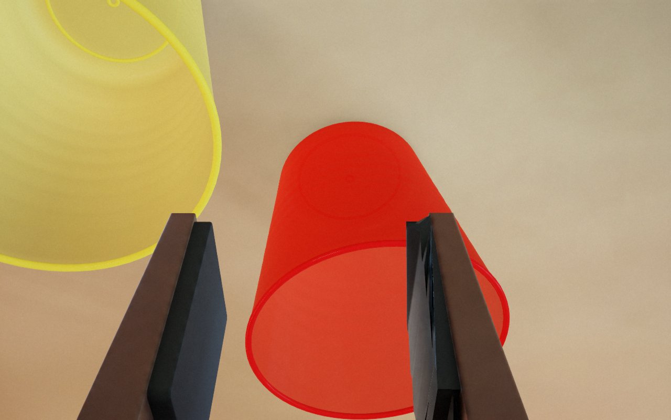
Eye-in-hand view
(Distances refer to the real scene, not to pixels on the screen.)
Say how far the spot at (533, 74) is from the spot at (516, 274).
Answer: Approx. 10.0 cm.
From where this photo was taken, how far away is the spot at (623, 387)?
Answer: Approx. 34.3 cm.
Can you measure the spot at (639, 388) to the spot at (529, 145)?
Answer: Approx. 18.9 cm.
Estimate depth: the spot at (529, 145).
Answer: Approx. 23.8 cm.
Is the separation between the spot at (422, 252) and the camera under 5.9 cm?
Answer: Nope.
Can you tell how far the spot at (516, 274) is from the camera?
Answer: Approx. 28.1 cm.
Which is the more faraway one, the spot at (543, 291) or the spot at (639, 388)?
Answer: The spot at (639, 388).
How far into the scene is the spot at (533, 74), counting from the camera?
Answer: Approx. 21.9 cm.
